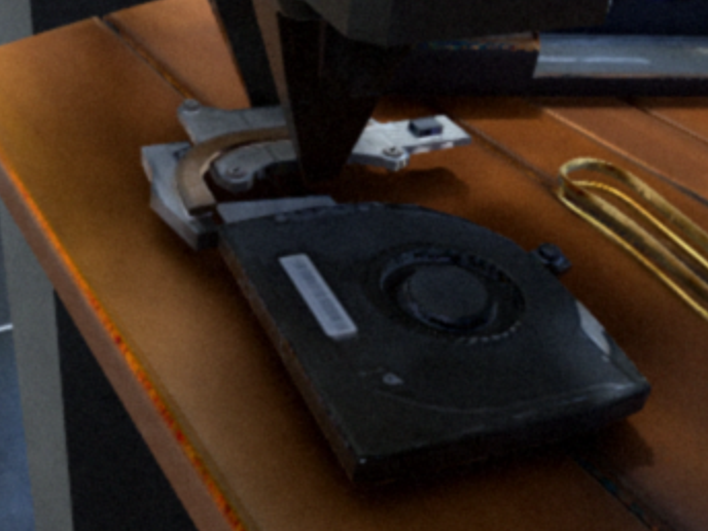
* **the point at (x=451, y=420) depth (centimetres):** 18.6
* **farther from lens, the point at (x=447, y=402) or the point at (x=151, y=484):** point at (x=151, y=484)
* **spatial distance the point at (x=447, y=402) to the point at (x=151, y=484) (centimetres):** 65.3
* **camera depth of the point at (x=441, y=387) (centimetres):** 19.4
* **far object the point at (x=579, y=36) vs the point at (x=350, y=291):** point at (x=579, y=36)
